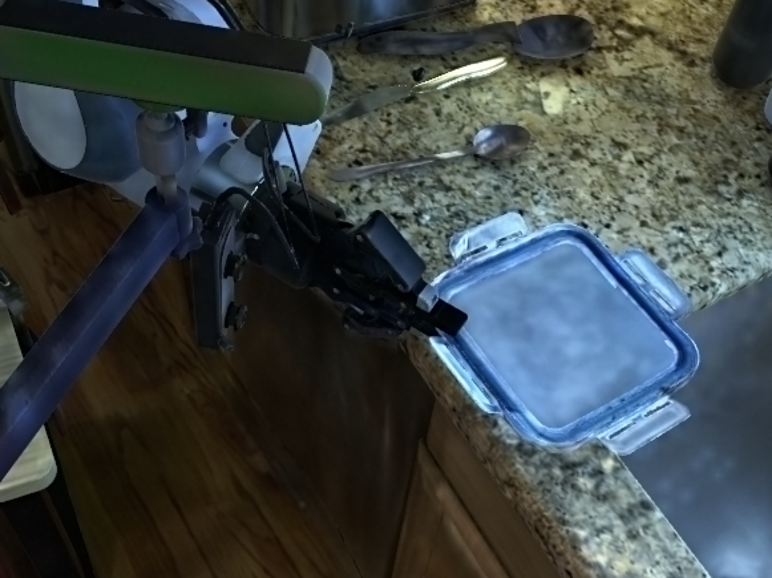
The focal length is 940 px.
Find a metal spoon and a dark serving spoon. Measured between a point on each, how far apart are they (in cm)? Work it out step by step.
Metal spoon: pixel (488, 144), depth ≈ 93.4 cm
Dark serving spoon: pixel (569, 41), depth ≈ 101.8 cm
Offset across the image ≈ 16.3 cm
Depth offset = 101.8 - 93.4 = 8.4 cm
Total distance = √(offset across the image² + depth offset²) = √(16.3² + 8.4²) = 18.3 cm
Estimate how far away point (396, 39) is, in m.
0.98
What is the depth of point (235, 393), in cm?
181.3
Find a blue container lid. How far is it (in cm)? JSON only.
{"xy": [566, 355], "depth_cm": 73.1}
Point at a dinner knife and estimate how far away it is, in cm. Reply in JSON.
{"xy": [372, 102], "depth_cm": 94.6}
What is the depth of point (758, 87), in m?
1.03
